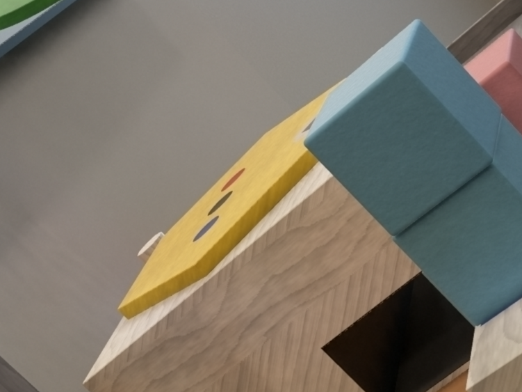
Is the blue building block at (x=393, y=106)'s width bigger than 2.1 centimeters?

yes

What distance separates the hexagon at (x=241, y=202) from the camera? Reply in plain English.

Relative to the camera, the hexagon at (x=241, y=202) sits at a depth of 45.3 centimeters.

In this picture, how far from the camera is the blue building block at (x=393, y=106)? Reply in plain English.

From where the picture was taken, the blue building block at (x=393, y=106) is about 25.9 centimeters away.

